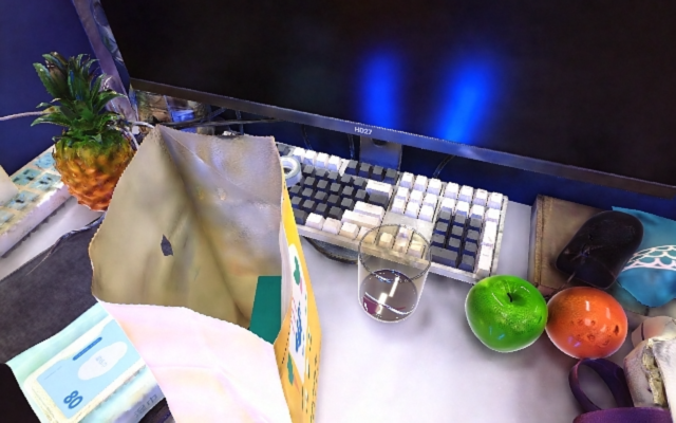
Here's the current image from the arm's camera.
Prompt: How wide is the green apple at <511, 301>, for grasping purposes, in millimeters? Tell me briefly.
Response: The green apple at <511, 301> is approximately 81 mm in width.

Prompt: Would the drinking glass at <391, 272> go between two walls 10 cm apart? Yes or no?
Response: yes

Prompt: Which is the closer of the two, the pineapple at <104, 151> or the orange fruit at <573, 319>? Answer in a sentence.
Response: Of the two, the pineapple at <104, 151> and the orange fruit at <573, 319>, the one nearest the camera is the orange fruit.

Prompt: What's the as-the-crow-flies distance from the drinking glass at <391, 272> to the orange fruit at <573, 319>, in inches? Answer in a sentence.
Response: Going straight from the drinking glass at <391, 272> to the orange fruit at <573, 319> covers 7.9 in.

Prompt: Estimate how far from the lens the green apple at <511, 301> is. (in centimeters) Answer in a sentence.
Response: The distance between the lens and the green apple at <511, 301> is 42.9 cm.

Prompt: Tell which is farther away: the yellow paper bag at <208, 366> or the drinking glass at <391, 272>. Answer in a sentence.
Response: Of the yellow paper bag at <208, 366> and the drinking glass at <391, 272>, the more remote from the camera is the drinking glass.

